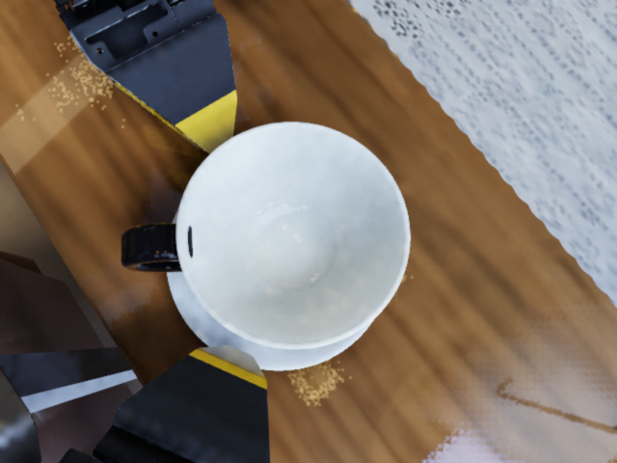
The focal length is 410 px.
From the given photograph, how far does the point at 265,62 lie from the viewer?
0.281m

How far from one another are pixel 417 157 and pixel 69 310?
0.812 meters

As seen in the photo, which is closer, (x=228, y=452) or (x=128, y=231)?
(x=228, y=452)

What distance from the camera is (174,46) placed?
18.9 centimetres

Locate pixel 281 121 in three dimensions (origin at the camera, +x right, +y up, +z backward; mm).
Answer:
(-18, 73, -272)

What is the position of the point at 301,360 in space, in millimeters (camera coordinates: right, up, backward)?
(-4, -70, -223)

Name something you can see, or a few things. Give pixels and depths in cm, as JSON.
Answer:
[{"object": "cup", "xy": [318, 205], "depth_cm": 23.8}]

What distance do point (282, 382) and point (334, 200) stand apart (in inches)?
4.22

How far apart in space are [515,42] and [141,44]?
26.7 centimetres

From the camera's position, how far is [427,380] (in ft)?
0.790

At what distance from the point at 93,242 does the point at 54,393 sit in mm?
259

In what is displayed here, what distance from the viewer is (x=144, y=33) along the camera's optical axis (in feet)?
0.633

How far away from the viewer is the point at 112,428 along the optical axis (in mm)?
146

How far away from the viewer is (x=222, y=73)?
0.203 metres

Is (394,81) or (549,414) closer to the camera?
(549,414)

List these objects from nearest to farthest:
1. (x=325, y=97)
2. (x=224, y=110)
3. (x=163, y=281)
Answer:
(x=224, y=110), (x=163, y=281), (x=325, y=97)

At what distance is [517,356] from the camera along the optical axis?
9.84 inches

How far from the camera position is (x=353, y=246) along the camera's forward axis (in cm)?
22.9
